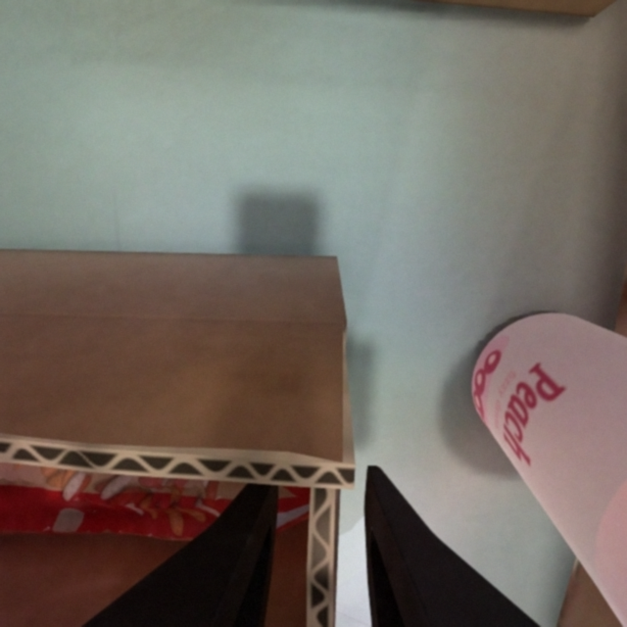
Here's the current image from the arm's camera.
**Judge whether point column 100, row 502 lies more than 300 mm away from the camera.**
no

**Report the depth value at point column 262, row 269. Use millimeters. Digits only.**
182

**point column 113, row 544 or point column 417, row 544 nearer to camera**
point column 417, row 544

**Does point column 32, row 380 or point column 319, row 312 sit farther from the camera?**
point column 319, row 312

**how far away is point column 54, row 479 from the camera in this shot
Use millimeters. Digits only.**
157

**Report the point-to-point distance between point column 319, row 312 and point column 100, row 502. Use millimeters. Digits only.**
114

